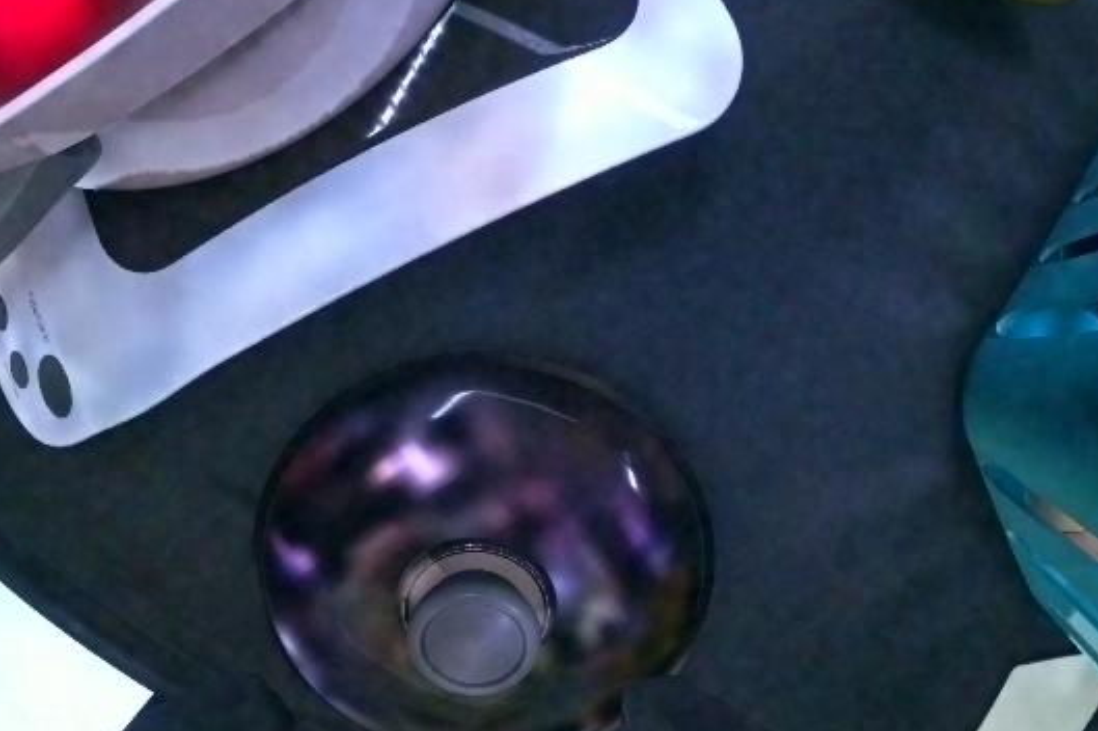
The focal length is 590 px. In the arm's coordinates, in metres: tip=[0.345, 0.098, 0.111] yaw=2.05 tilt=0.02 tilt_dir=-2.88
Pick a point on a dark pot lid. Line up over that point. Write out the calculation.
Dark pot lid: at (484, 576)
Going straight down, the gripper lands at: (468, 589)
Offset right in the image ≈ 0.003 m
Offset up in the image ≈ 0.000 m
Image right, in the arm's axes = (cos(yaw), sin(yaw)) = (cos(2.05), sin(2.05)) = (-0.461, 0.887)
Image up, in the arm's axes = (-sin(yaw), cos(yaw)) = (-0.887, -0.461)
Move = offset right × image right + offset up × image up = 0.003 × (-0.461, 0.887) + 0.000 × (-0.887, -0.461) = (-0.001, 0.003) m
Target = tip + move = (0.345, 0.098) + (-0.001, 0.003) = (0.344, 0.101) m
Distance to move = √((-0.001)² + 0.003²) = 0.003 m
Lined up before moving (within 0.02 m)? 0.003 < 0.02, so yes
